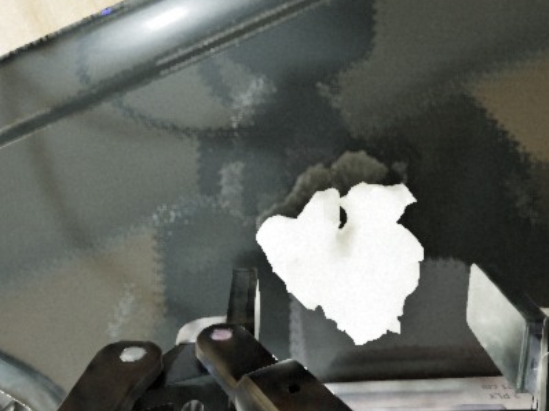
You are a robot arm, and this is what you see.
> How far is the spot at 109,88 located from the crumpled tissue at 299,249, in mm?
89 mm
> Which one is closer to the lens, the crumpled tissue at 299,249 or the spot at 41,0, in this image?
The crumpled tissue at 299,249
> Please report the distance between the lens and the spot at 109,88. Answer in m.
0.189 m
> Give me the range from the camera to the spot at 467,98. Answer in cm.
20.0 cm
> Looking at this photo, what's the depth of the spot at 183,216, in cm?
21.2 cm
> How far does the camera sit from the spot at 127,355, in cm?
11.1 cm
